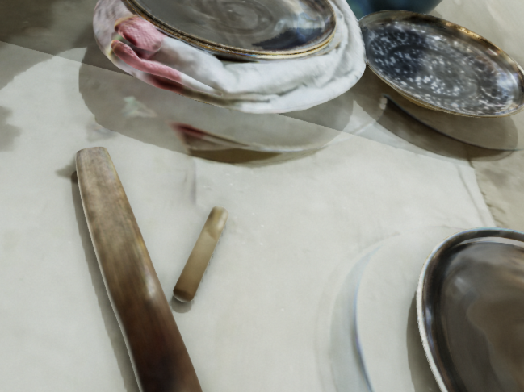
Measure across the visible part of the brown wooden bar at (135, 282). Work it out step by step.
Actual size ≈ 4.4 cm
Endpoints: (107, 292), (157, 276)
Apparent size = √((157 - 107)² + (292 - 276)²) = 52 px
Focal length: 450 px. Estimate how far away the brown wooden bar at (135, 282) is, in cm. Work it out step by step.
Distance from the camera = focal length · actual size / apparent size = 450 · 4.4 / 52 = 38.1 cm
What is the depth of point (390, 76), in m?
0.746
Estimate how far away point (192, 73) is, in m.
0.544
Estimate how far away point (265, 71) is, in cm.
56.1
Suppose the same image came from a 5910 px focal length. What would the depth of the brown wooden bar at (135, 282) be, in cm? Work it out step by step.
Distance from the camera = focal length · actual size / apparent size = 5910 · 4.4 / 52 = 500.1 cm
